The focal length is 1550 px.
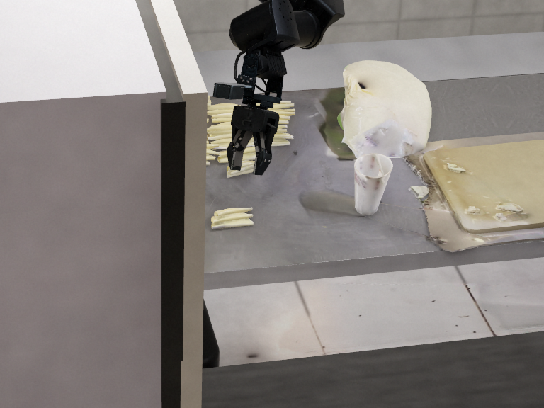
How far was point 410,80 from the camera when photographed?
11.491ft

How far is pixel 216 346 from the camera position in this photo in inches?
158.00

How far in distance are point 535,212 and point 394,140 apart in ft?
1.184

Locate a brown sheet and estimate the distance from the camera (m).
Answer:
(446, 227), 3.124 m

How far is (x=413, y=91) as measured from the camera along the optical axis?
3.456 metres

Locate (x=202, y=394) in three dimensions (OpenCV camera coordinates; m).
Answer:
(-0.170, 0.469, 3.817)

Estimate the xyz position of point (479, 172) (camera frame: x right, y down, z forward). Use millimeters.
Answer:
(440, -67, 3289)

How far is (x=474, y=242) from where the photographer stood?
308.4 cm

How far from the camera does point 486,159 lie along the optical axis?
333.6 centimetres

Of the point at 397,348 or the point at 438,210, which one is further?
the point at 397,348

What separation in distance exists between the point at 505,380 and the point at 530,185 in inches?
32.61

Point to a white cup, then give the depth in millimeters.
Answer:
(378, 164), 3157 millimeters

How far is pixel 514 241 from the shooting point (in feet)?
10.165

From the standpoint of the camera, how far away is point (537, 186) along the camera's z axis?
10.660ft

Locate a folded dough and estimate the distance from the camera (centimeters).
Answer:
(224, 219), 308.7 centimeters

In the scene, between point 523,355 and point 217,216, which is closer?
point 217,216

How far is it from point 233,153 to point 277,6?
308 millimetres

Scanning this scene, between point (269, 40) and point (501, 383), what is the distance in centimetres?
127.3

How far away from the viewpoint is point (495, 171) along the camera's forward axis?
10.804 feet

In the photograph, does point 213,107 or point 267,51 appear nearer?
point 267,51
